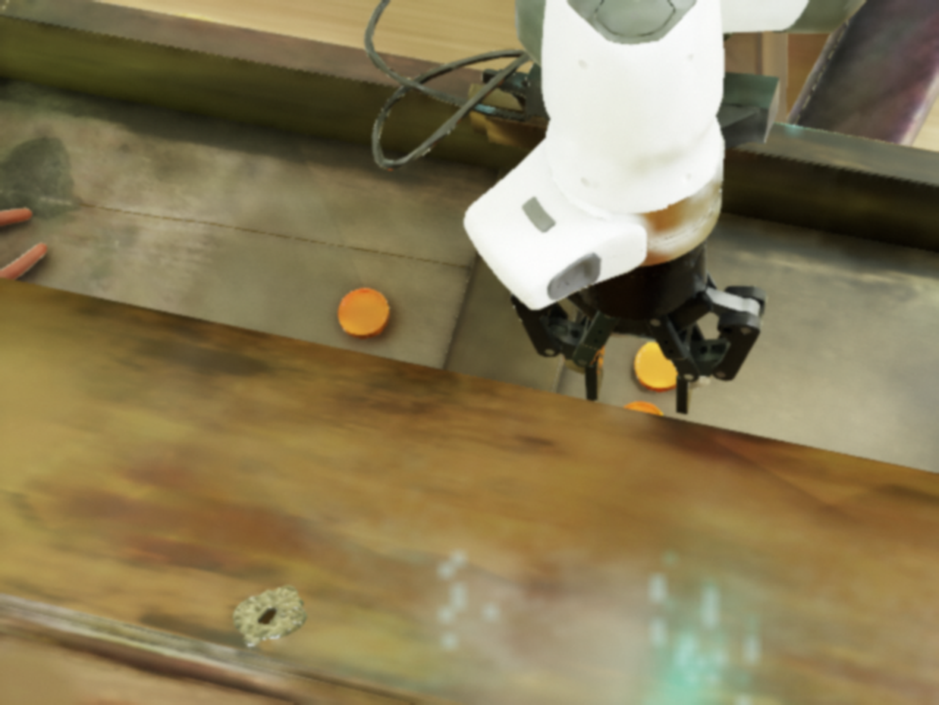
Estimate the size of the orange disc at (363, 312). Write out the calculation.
Real span ≈ 3.2 cm
Edge pixels: (345, 331), (382, 295)
Apparent span = sqrt((382 - 345)^2 + (331 - 295)^2) = 52 px
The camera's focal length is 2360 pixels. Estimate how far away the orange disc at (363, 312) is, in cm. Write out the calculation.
Distance = focal length * real span / apparent span = 2360 * 3.2 / 52 = 145.2 cm
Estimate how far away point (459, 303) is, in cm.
145.4
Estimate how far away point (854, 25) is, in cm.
223.1
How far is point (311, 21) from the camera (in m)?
2.357
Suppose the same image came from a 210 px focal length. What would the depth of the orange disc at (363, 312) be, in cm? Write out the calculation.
Distance = focal length * real span / apparent span = 210 * 3.2 / 52 = 12.9 cm
